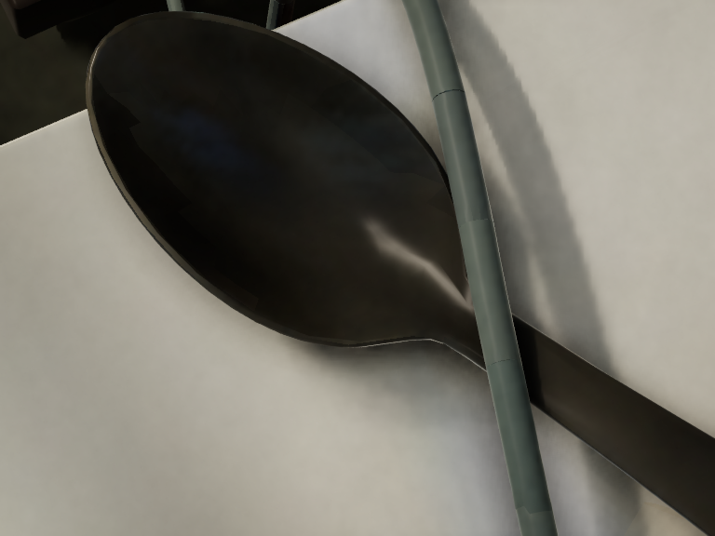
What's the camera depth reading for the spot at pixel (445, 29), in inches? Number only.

27.9

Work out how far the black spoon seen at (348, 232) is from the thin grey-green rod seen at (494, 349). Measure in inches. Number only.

2.2

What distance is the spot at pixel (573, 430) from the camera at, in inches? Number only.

26.7

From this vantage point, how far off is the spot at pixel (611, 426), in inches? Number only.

26.6

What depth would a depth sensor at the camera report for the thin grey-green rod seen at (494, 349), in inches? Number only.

26.7

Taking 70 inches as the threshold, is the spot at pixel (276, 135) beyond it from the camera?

No.

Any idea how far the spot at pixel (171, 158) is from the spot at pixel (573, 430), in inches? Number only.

4.7

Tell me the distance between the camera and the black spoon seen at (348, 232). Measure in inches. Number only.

28.0

